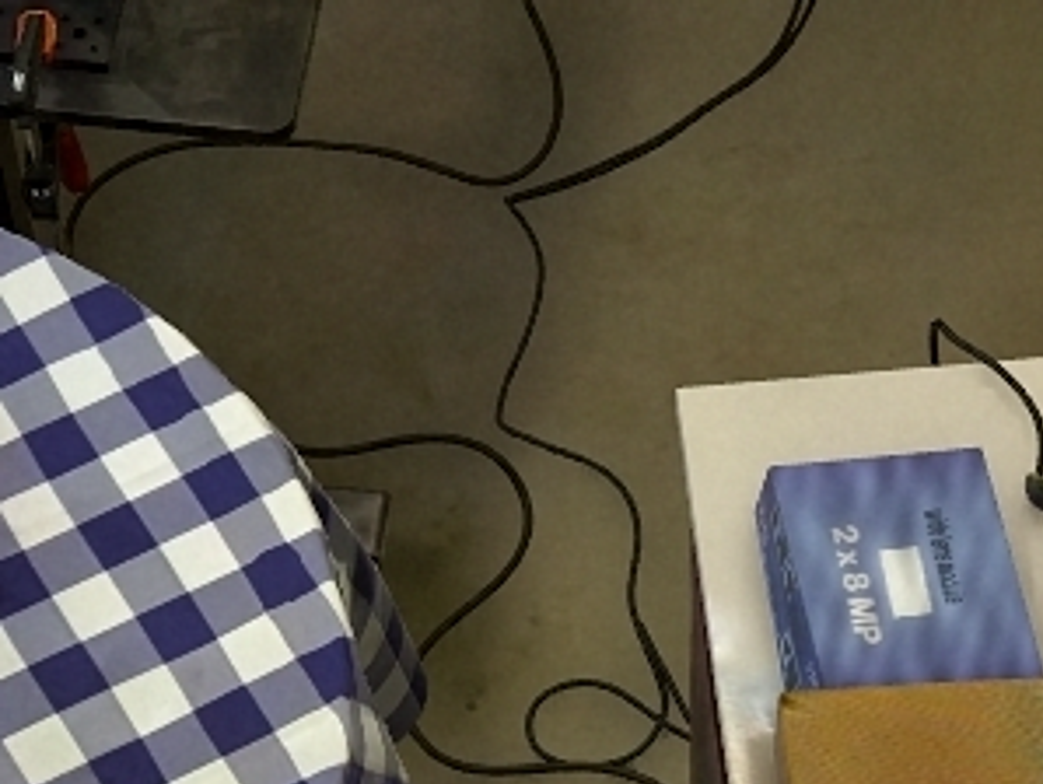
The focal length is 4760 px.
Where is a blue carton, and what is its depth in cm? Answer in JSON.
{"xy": [939, 554], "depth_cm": 326.0}
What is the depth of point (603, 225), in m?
4.386
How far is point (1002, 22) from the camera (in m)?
4.519
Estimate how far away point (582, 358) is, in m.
4.314
